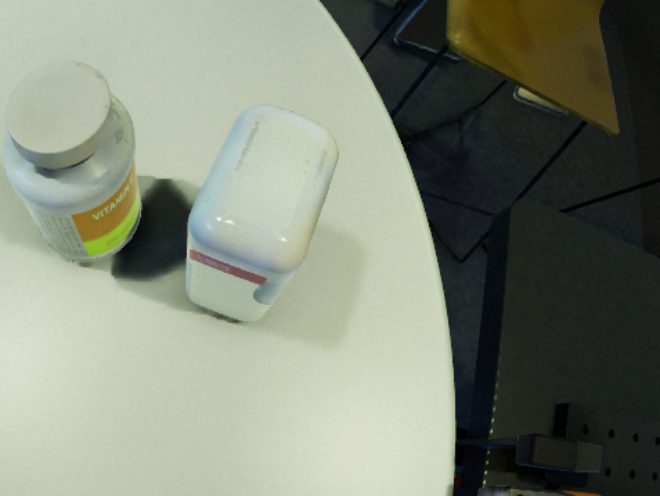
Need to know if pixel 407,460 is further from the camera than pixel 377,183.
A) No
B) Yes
A) No

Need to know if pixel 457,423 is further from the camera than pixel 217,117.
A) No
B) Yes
B) Yes

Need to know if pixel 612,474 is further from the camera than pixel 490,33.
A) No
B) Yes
A) No

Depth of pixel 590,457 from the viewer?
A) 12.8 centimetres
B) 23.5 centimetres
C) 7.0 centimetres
B) 23.5 centimetres

